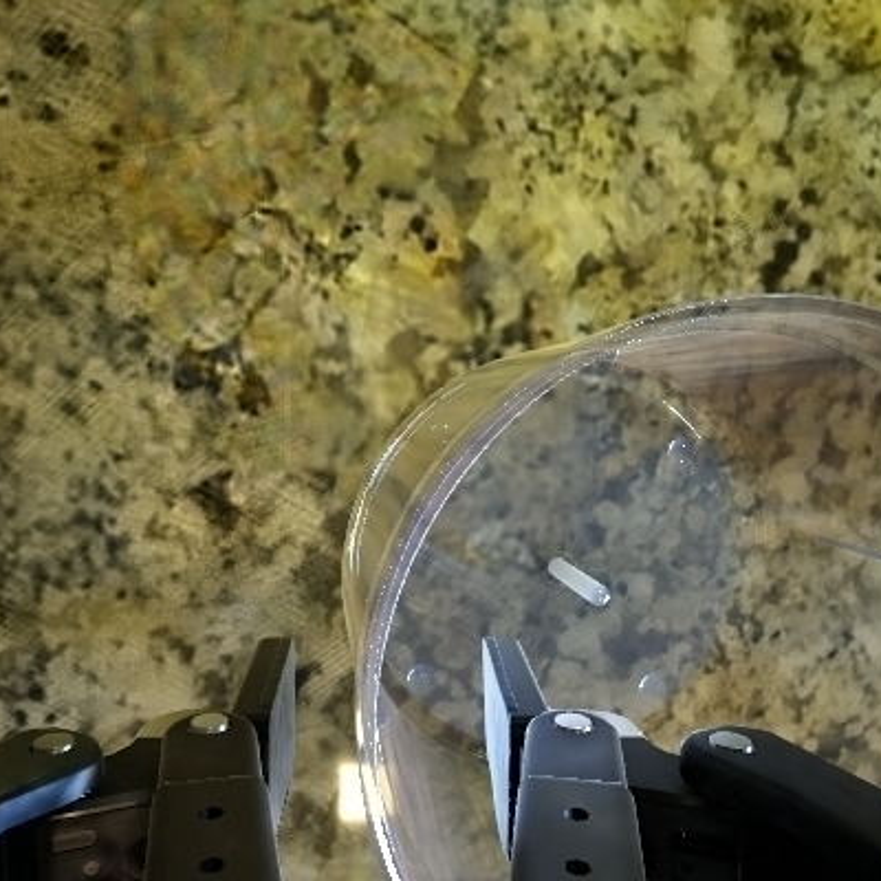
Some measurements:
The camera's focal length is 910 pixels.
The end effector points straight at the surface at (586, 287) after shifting 6 cm to the right and 8 cm up.
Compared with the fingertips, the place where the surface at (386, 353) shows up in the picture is higher.
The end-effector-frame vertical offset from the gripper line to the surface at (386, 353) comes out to 6 cm up.
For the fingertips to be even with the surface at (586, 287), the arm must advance 9 cm.
